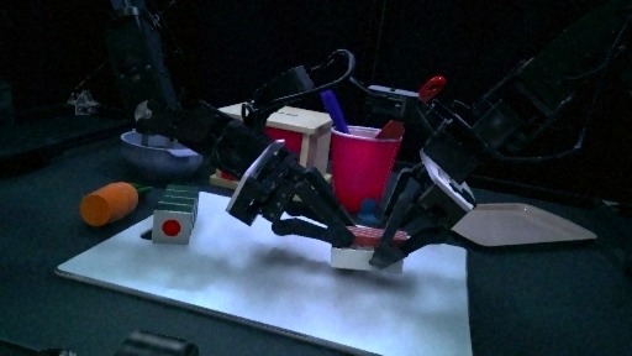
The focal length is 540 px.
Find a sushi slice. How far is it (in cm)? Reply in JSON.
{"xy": [175, 228], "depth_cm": 54.8}
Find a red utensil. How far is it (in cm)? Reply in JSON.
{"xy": [390, 129], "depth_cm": 68.2}
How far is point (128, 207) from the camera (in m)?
0.606
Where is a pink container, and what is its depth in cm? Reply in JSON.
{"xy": [357, 166], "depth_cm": 70.8}
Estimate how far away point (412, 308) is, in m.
0.492
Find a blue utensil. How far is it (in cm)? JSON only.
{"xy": [337, 115], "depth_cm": 73.4}
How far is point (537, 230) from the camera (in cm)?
77.6
